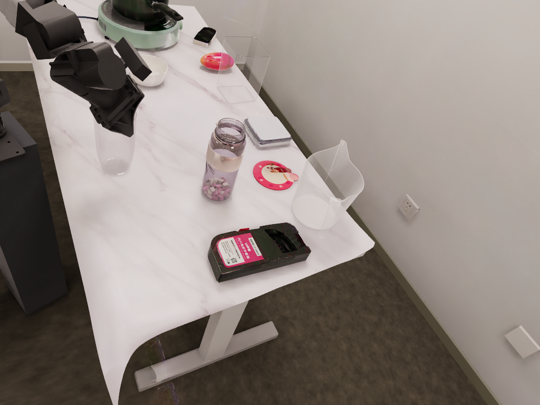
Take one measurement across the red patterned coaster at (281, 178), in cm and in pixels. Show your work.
True span: about 11.6 cm
Opposite edges: (254, 166), (292, 185)
Apparent span = sqrt((292 - 254)^2 + (185 - 166)^2) = 42 px
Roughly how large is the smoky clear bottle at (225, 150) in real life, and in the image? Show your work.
True span: about 20.5 cm
Opposite edges: (213, 201), (233, 118)
Apparent span = sqrt((233 - 213)^2 + (201 - 118)^2) = 85 px
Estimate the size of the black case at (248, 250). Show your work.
True span: about 21.6 cm
Opposite edges: (209, 261), (300, 237)
Apparent span = sqrt((300 - 209)^2 + (261 - 237)^2) = 94 px
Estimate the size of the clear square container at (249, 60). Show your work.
True span: about 20.8 cm
Opposite edges: (238, 104), (248, 37)
Apparent span = sqrt((248 - 238)^2 + (104 - 37)^2) = 68 px
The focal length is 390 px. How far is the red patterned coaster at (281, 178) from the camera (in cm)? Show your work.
Distance = focal length * true span / apparent span = 390 * 11.6 / 42 = 107.7 cm
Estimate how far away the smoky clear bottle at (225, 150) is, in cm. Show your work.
Distance = focal length * true span / apparent span = 390 * 20.5 / 85 = 94.1 cm
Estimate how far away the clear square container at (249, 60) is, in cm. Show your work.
Distance = focal length * true span / apparent span = 390 * 20.8 / 68 = 119.3 cm
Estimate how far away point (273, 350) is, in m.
1.48
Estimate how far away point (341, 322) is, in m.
1.64
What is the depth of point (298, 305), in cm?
164.4
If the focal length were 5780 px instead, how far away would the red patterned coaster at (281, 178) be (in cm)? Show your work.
Distance = focal length * true span / apparent span = 5780 * 11.6 / 42 = 1596.4 cm
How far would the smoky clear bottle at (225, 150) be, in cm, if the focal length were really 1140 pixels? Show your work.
Distance = focal length * true span / apparent span = 1140 * 20.5 / 85 = 274.9 cm
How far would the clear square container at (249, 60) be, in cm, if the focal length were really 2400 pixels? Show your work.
Distance = focal length * true span / apparent span = 2400 * 20.8 / 68 = 734.1 cm
